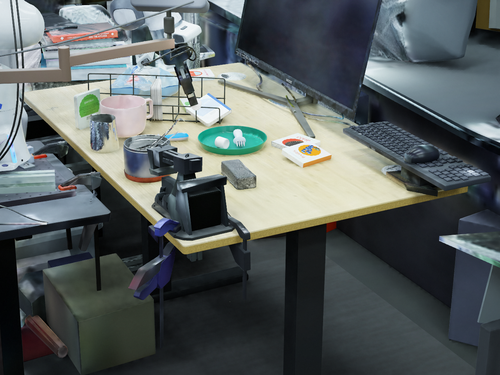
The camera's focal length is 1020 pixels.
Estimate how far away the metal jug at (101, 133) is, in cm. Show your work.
True size ≈ 7.1 cm
Edge pixels: (89, 133), (117, 133)
Size in pixels = 117 - 89 = 28 px
Distance from the camera = focal length * true size / size in pixels = 1020 * 7.1 / 28 = 258.6 cm
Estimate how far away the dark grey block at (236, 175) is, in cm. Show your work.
True size ≈ 5.8 cm
Edge pixels: (230, 182), (246, 166)
Size in pixels = sqrt((246 - 230)^2 + (182 - 166)^2) = 23 px
Distance from the camera = focal length * true size / size in pixels = 1020 * 5.8 / 23 = 257.2 cm
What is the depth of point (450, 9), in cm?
344.0
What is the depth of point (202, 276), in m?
3.583
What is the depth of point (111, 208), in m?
4.202
